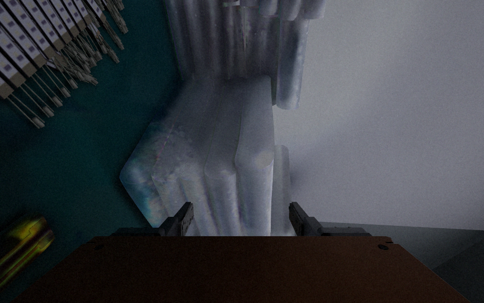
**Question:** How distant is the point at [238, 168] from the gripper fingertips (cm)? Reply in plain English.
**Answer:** From the fingertips, the distance to the point at [238, 168] comes to 8.8 cm.

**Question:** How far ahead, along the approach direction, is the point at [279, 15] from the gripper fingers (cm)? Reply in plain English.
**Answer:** The approach-axis offset between the TCP and the point at [279, 15] is 26.4 cm.

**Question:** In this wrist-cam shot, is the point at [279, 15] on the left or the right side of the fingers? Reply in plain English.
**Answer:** Relative to my fingers, the point at [279, 15] is on my right.

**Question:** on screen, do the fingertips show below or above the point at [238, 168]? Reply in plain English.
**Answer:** In the picture, the fingertips are below the point at [238, 168].

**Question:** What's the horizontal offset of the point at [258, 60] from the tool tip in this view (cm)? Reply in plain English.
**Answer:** In the left-right direction, the point at [258, 60] is displaced from the claw by 3.8 cm right.

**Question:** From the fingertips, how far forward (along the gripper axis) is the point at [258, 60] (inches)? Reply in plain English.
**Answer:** In the pointing direction, the distance still to close between the jaws and the point at [258, 60] is 13.2 in.

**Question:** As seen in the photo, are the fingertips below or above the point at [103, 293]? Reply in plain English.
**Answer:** In the photo, the fingertips are above the point at [103, 293].

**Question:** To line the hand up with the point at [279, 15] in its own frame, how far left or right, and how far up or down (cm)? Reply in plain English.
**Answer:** The alignment correction needed for the point at [279, 15] in gripper coordinates is 7.2 cm right and 27.1 cm up.

